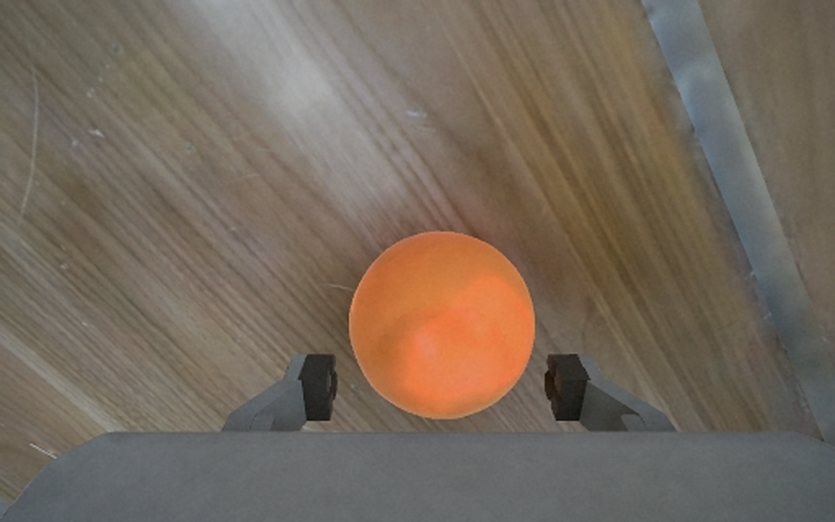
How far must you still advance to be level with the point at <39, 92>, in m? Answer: 0.067 metres.
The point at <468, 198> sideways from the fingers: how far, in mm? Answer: 15 millimetres right.
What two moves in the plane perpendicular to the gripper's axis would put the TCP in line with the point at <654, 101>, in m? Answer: 0.092 metres right / 0.088 metres up.
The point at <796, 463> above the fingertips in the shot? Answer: No.
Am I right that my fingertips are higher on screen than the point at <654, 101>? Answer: No.
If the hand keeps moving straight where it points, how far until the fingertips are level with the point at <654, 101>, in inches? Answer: 2.5 inches.
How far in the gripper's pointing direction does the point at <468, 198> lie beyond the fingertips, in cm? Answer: 6.5 centimetres.
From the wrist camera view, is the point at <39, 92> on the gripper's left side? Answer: Yes.
